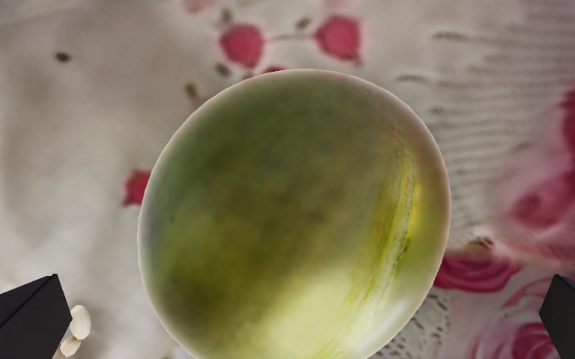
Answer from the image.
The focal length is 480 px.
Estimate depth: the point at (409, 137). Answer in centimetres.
9.0
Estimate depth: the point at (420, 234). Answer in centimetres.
8.9
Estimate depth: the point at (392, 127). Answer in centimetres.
8.9
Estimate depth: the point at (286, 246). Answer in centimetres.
8.0
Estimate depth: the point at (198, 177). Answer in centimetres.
8.6
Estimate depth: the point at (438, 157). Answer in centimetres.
9.6
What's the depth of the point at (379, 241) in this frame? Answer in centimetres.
8.4
